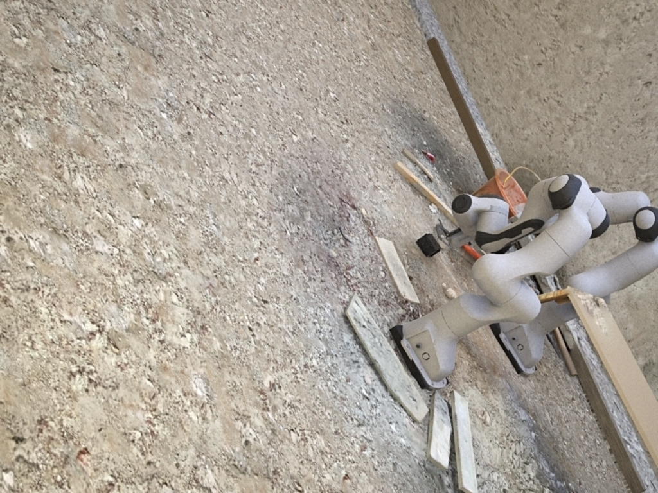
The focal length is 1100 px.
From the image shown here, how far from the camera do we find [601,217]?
3199mm

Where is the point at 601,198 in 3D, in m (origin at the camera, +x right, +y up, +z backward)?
(0.954, 0.168, -3.868)

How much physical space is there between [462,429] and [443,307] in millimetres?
360

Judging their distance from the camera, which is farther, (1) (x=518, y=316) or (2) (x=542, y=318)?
(2) (x=542, y=318)

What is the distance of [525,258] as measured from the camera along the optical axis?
3129 millimetres

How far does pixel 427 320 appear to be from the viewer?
325.8 cm

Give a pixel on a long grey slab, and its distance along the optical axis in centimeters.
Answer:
[375, 351], 308.0 centimeters

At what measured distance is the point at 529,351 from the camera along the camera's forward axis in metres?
3.924

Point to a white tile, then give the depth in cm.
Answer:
[401,275], 355.5 cm

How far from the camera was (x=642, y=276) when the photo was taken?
3777 mm

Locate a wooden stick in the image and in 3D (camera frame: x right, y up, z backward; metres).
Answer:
(435,200), at (0.403, 0.174, -4.181)

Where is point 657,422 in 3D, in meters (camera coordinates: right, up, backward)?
(1.005, -0.538, -3.381)

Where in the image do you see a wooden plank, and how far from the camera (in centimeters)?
[639, 413], 333.5 centimeters

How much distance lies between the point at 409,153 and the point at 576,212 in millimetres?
1195

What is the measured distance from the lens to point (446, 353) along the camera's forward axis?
324.0 centimetres

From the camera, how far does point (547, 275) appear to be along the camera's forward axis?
3144mm

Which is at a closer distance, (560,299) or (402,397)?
(402,397)

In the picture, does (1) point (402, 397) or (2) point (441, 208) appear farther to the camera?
(2) point (441, 208)

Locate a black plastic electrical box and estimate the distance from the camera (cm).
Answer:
(426, 248), 379.6 cm

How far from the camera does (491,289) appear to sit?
3.126 metres

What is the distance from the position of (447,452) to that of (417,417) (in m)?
0.130

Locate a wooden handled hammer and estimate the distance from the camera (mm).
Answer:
(572, 370), 4387 mm

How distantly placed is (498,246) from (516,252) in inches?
13.60
